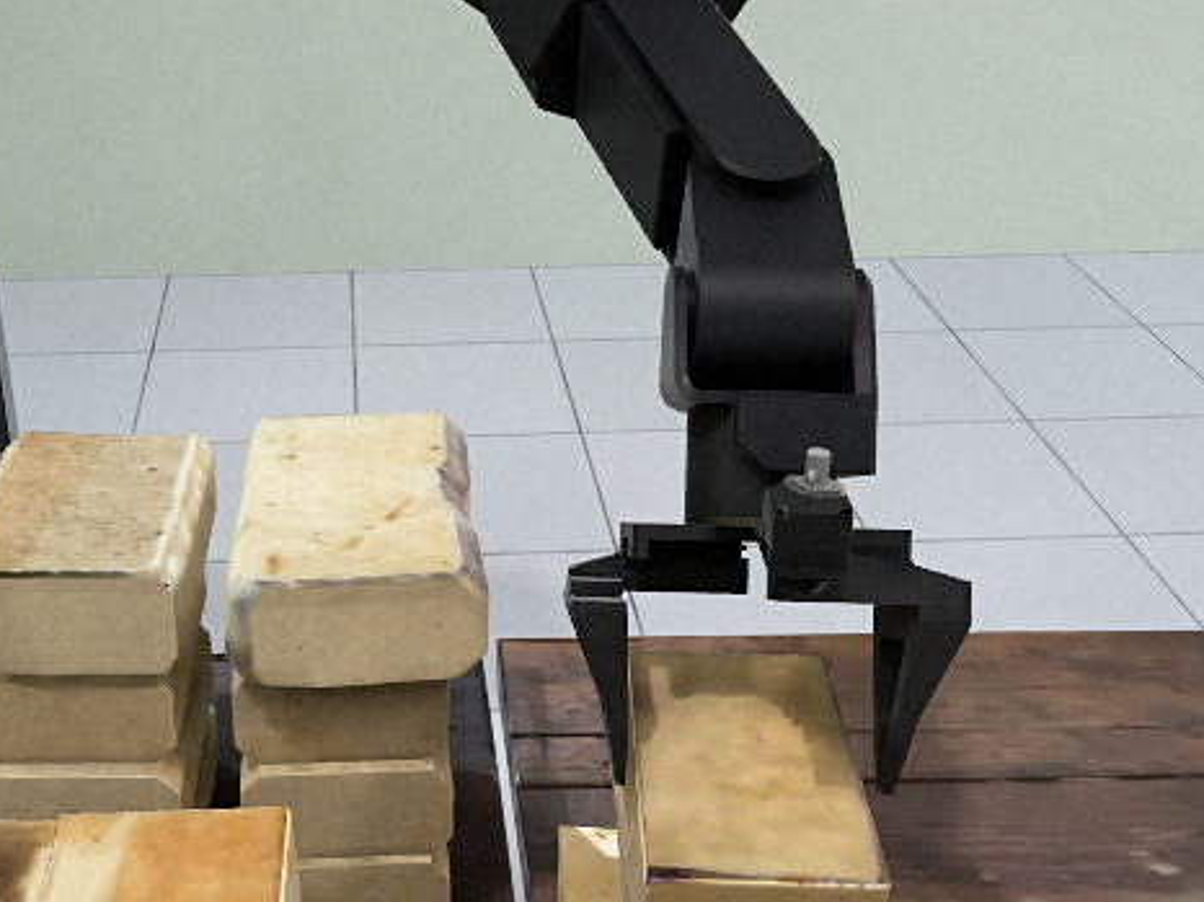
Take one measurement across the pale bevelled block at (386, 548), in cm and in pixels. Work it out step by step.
Actual size ≈ 10.5 cm
Endpoints: (230, 552), (480, 547)
Apparent size = √((480 - 230)² + (552 - 547)²) = 250 px
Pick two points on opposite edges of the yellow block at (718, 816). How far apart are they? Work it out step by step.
Actual size ≈ 9.1 cm
Endpoints: (625, 813), (872, 821)
Apparent size = √((872 - 625)² + (821 - 813)²) = 247 px
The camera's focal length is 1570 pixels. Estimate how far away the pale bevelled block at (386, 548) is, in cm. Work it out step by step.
Distance = focal length × actual size / apparent size = 1570 × 10.5 / 250 = 65.9 cm
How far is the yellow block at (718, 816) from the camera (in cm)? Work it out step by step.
Distance = focal length × actual size / apparent size = 1570 × 9.1 / 247 = 57.8 cm
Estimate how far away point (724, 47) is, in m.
0.655
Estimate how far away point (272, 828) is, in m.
0.574
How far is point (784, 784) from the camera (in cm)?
59.2
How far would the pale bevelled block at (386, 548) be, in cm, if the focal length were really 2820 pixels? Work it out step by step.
Distance = focal length × actual size / apparent size = 2820 × 10.5 / 250 = 118.4 cm
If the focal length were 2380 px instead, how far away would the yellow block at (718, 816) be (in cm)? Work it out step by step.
Distance = focal length × actual size / apparent size = 2380 × 9.1 / 247 = 87.7 cm
